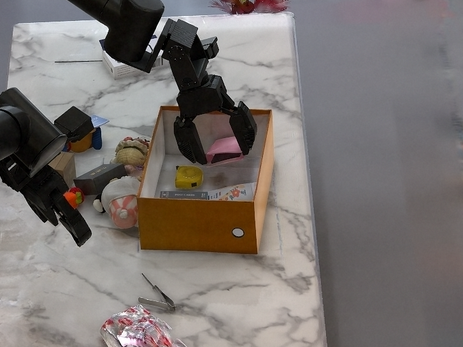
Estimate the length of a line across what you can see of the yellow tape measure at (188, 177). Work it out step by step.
Real size ≈ 5.0 cm
Opposite edges: (175, 177), (203, 177)
Apparent size = 203 - 175 = 28 px
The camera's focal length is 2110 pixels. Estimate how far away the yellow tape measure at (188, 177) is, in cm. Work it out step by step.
Depth = focal length × real size / apparent size = 2110 × 5.0 / 28 = 376.8 cm
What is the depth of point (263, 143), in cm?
396.0
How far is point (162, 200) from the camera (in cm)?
371.2
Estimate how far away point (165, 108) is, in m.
3.95
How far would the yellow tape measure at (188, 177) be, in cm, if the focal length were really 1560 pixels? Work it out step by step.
Depth = focal length × real size / apparent size = 1560 × 5.0 / 28 = 278.6 cm
